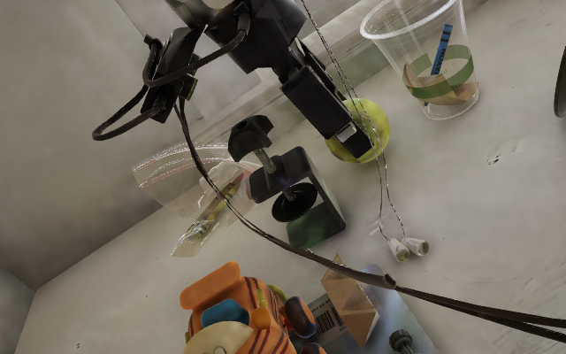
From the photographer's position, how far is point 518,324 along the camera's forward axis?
16.8 cm

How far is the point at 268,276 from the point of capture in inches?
16.89

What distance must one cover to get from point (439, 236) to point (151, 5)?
37.4cm

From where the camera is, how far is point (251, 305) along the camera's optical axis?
1.026 ft

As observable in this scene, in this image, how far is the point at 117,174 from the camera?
2.022 feet

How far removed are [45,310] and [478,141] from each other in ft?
1.759

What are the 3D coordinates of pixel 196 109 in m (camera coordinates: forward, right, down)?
(0.601, -0.106, -0.083)

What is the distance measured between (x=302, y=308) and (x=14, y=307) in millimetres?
463

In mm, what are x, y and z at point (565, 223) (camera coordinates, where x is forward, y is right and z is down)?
(313, 182, 30)

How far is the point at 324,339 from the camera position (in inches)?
12.78

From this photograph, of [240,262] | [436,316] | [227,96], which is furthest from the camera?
[227,96]

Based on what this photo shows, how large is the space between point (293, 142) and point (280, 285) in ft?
0.730

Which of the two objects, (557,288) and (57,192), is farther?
(57,192)

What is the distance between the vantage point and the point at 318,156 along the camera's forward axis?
1.757 ft

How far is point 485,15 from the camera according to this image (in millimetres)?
574

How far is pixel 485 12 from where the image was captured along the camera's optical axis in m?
0.578

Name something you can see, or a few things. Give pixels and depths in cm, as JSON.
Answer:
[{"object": "blind cord", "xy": [424, 246], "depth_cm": 35.6}, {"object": "orange toy car", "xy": [243, 319], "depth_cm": 31.3}, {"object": "clear cup", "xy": [415, 48], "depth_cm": 40.7}, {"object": "black clamp", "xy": [294, 202], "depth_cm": 41.9}]

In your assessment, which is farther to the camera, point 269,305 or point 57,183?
point 57,183
